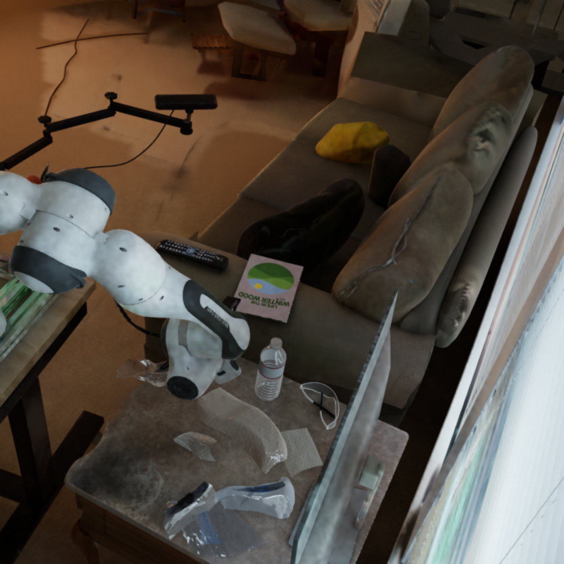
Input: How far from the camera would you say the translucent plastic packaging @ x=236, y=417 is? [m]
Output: Approx. 1.61 metres
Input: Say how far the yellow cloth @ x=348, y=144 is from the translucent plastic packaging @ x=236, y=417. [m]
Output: Approx. 1.51 metres
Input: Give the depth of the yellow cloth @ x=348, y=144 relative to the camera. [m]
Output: Approx. 2.77 metres
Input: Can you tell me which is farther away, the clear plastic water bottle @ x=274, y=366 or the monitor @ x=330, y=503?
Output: The clear plastic water bottle
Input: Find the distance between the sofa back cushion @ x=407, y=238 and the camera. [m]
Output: Approx. 1.80 metres
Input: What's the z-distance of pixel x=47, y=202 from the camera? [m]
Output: Approx. 1.08 metres
